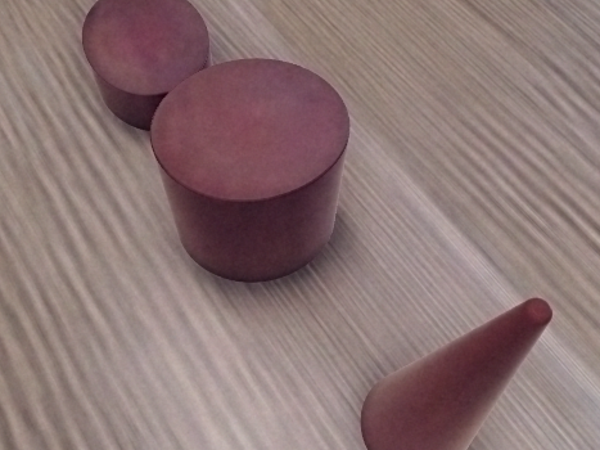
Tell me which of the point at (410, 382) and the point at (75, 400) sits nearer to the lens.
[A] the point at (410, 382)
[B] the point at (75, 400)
[A]
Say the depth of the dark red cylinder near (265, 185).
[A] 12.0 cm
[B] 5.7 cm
[A]
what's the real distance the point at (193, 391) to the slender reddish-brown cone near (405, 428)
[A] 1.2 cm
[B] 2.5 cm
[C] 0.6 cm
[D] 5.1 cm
[D]
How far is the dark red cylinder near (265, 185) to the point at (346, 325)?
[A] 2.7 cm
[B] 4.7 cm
[B]
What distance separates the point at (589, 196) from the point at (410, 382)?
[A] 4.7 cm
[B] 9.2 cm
[B]
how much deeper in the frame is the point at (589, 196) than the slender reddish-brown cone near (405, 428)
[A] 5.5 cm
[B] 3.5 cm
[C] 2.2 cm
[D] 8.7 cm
[A]
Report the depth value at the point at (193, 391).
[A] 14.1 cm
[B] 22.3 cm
[A]
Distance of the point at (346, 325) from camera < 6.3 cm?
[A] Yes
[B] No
[B]
